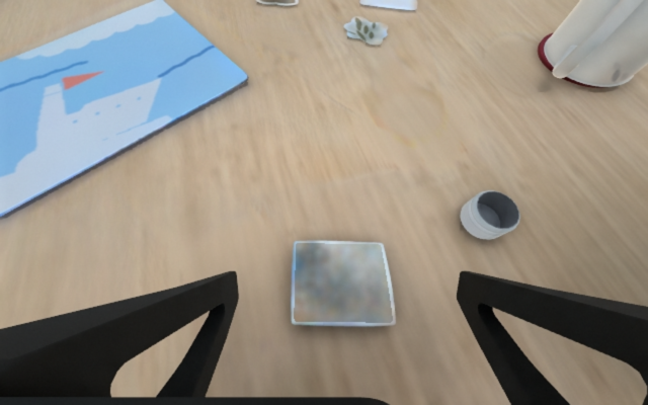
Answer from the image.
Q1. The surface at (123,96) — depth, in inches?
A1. 9.6in

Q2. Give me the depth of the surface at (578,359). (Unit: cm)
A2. 15.3cm

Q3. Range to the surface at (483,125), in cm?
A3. 23.3cm

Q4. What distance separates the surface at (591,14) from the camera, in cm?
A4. 22.1cm

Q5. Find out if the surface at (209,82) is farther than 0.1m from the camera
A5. Yes

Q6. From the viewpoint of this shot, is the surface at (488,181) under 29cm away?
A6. Yes

